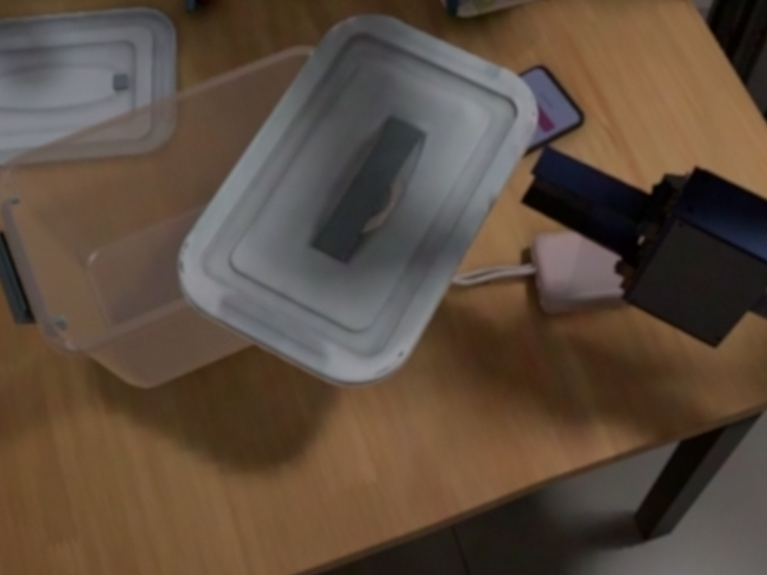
Q1. Tell me if the box lid at (454, 152) is wider than 5 inches. True or false?
A1. true

Q2. What's the camera depth reading for the box lid at (454, 152)? No need to be exact.
A2. Close to 39 inches.

